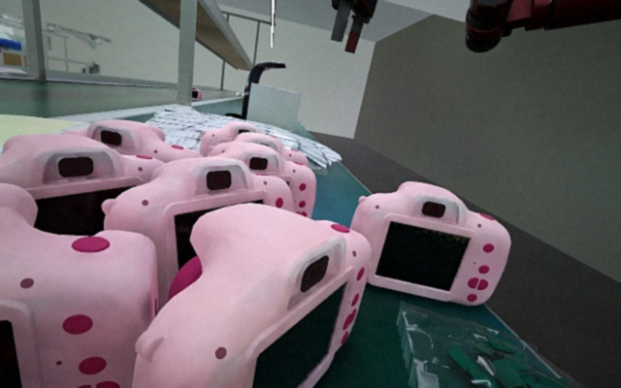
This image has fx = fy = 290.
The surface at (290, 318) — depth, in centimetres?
6.6

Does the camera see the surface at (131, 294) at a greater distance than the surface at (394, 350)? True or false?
false

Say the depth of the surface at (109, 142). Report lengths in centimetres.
16.6

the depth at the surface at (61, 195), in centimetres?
11.0

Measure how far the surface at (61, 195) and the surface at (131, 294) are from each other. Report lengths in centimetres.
7.2

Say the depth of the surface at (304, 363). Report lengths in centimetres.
8.6

